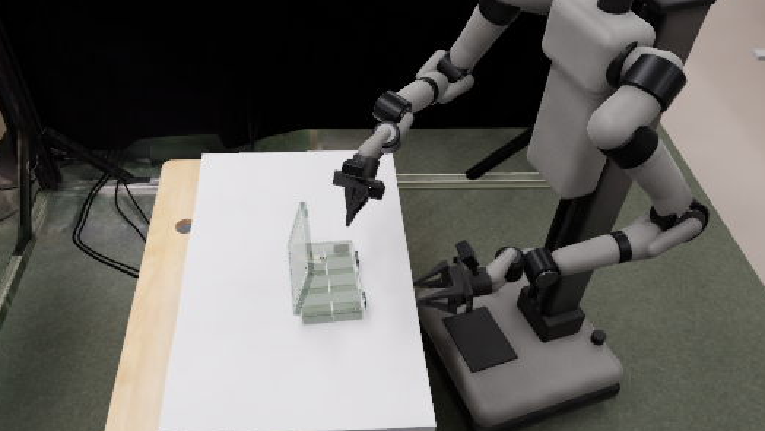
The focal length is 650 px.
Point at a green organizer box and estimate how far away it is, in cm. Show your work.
Location: (342, 300)
Edge pixels: (289, 265), (358, 258)
Size in pixels = √((358 - 289)² + (265 - 258)²) = 69 px
Real size ≈ 15.3 cm
Distance = focal length · real size / size in pixels = 650 · 15.3 / 69 = 144.1 cm
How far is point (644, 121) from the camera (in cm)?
111.8
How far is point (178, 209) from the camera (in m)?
1.582
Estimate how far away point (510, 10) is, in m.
1.311
